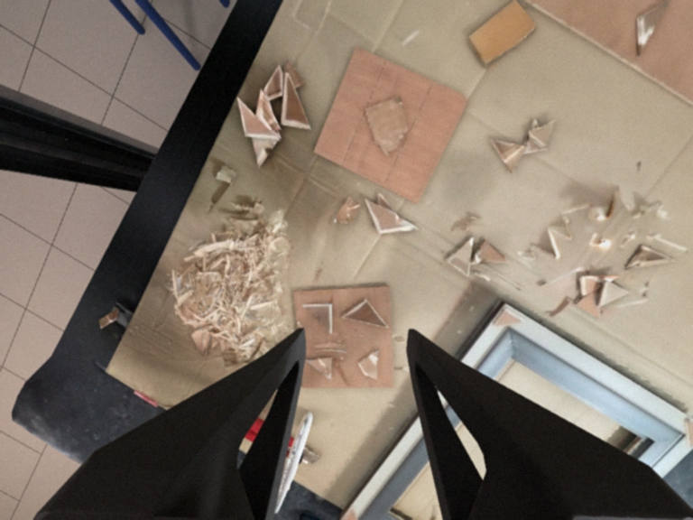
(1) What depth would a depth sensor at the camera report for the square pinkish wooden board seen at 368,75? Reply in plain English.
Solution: Somewhere near 249 millimetres.
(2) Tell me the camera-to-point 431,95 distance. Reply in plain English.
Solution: Its depth is about 249 millimetres.
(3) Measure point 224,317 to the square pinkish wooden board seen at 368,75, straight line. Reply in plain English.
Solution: Looks like 340 millimetres.
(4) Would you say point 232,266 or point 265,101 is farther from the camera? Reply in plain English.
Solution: My answer is point 232,266.
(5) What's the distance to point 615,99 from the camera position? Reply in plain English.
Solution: About 245 millimetres from the camera.
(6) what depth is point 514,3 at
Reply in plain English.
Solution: The camera is 233 millimetres from point 514,3.
